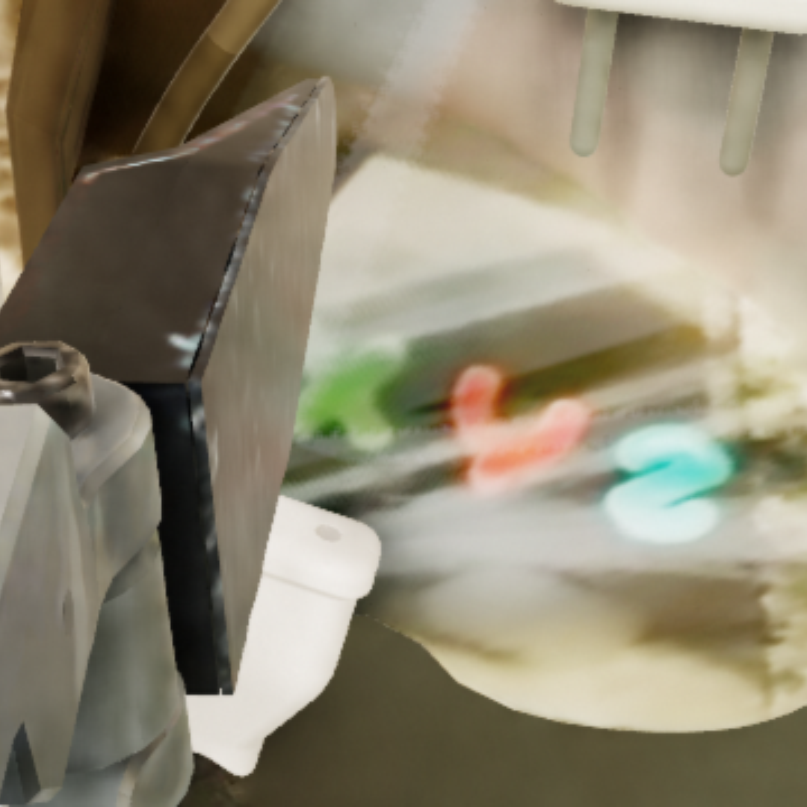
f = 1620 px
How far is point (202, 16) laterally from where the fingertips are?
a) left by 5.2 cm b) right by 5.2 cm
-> a
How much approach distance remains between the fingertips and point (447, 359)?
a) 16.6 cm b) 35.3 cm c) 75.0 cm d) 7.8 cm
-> d
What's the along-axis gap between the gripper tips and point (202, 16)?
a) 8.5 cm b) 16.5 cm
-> a
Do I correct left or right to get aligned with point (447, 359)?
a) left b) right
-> a
